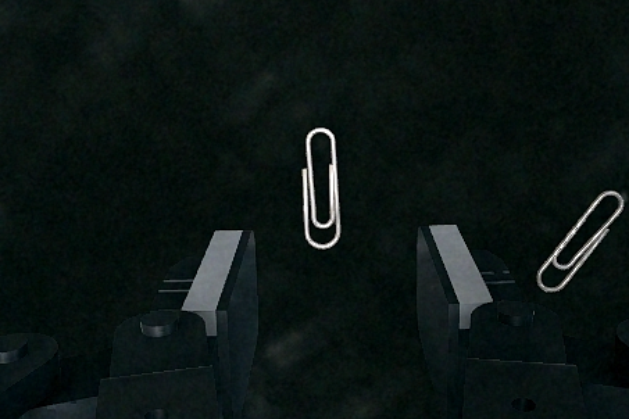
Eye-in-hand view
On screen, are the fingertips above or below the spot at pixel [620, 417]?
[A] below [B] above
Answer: [B] above
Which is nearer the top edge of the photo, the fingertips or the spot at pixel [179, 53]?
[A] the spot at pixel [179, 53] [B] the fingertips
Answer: [A] the spot at pixel [179, 53]
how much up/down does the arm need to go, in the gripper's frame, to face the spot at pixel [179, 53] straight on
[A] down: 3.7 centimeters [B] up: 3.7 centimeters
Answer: [B] up: 3.7 centimeters
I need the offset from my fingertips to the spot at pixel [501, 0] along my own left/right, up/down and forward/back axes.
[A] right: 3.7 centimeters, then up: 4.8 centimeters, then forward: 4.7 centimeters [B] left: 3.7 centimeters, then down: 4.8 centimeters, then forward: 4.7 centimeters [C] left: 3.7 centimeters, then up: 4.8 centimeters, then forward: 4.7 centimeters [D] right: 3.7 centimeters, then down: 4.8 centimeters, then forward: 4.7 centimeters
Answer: [A] right: 3.7 centimeters, then up: 4.8 centimeters, then forward: 4.7 centimeters
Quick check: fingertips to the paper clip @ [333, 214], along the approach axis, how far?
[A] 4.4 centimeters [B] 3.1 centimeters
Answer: [A] 4.4 centimeters
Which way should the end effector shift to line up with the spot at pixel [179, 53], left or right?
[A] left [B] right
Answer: [A] left
